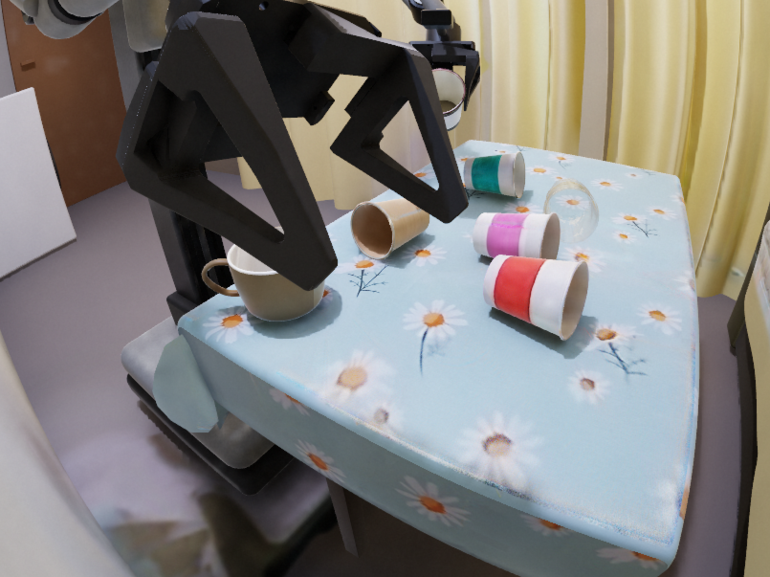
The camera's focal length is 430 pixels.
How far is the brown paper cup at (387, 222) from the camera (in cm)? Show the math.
Real span ≈ 6.5 cm
Edges: (373, 202), (402, 243)
Span in the image = √((402 − 373)² + (243 − 202)²) = 50 px
Depth = focal length × real span / span in the image = 430 × 6.5 / 50 = 55.9 cm
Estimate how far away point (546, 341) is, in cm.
37.5
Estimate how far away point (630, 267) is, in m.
0.46
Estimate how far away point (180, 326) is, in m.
0.47
